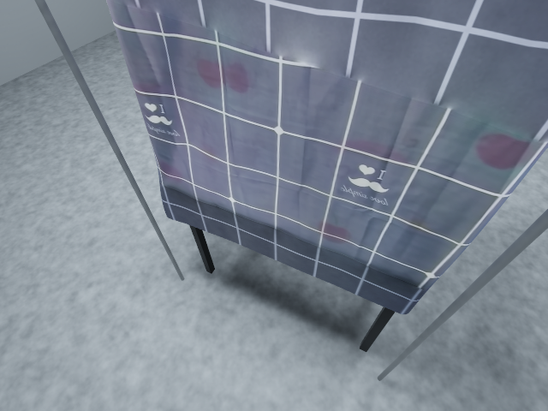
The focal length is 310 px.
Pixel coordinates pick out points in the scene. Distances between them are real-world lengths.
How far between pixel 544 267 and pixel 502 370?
701 millimetres

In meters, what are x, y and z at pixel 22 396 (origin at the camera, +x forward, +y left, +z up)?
(1.385, 1.111, -0.846)

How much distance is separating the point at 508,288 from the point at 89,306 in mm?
2222

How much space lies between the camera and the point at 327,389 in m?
1.383

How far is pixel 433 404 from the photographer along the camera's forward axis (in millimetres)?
1338

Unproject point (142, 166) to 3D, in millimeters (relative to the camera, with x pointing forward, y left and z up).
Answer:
(2349, 985, 292)

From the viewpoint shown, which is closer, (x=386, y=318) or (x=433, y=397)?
(x=386, y=318)

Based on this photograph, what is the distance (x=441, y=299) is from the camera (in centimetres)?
163.9

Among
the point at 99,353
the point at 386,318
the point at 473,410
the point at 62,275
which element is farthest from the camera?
the point at 62,275

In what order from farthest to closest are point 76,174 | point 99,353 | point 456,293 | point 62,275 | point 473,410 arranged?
1. point 76,174
2. point 62,275
3. point 456,293
4. point 99,353
5. point 473,410

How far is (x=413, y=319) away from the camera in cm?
157.3

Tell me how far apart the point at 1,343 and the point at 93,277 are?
47.8 centimetres

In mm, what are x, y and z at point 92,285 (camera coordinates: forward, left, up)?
(1726, 998, -441)

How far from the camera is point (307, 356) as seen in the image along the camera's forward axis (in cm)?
147.0

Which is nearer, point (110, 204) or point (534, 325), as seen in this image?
point (534, 325)

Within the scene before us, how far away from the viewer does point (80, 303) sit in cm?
166.0

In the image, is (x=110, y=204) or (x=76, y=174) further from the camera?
(x=76, y=174)

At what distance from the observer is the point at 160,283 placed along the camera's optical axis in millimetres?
1725

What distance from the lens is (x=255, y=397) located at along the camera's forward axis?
1.367 metres

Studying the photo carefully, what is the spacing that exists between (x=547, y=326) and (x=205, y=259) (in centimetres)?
173.7

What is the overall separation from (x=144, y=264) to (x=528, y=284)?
6.962ft

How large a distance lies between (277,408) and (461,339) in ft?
3.052

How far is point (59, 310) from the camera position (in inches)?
64.49
